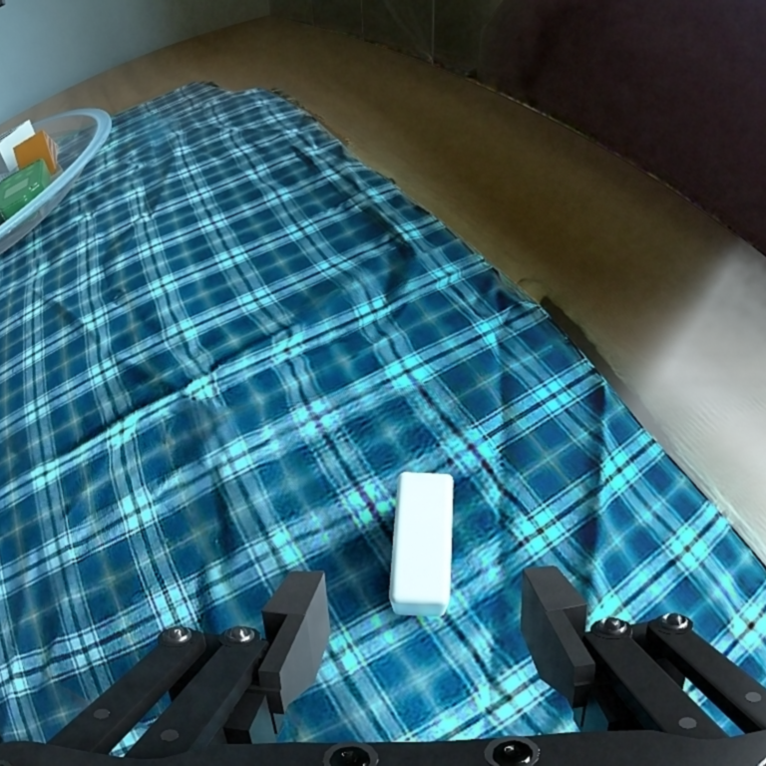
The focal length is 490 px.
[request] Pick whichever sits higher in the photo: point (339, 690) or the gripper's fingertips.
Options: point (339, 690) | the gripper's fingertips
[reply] the gripper's fingertips
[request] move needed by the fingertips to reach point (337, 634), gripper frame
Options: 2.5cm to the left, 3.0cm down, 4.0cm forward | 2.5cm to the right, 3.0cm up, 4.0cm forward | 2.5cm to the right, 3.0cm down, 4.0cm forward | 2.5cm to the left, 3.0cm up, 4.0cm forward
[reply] 2.5cm to the left, 3.0cm down, 4.0cm forward
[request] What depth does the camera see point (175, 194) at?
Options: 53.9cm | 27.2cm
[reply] 27.2cm
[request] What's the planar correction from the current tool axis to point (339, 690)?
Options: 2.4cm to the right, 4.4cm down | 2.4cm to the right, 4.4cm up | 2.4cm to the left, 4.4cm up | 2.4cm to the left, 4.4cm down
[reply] 2.4cm to the left, 4.4cm down
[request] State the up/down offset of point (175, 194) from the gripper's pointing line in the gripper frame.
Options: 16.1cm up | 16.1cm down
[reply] 16.1cm up
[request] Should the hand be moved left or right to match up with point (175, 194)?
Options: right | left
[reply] left
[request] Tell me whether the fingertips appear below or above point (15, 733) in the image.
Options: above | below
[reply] above
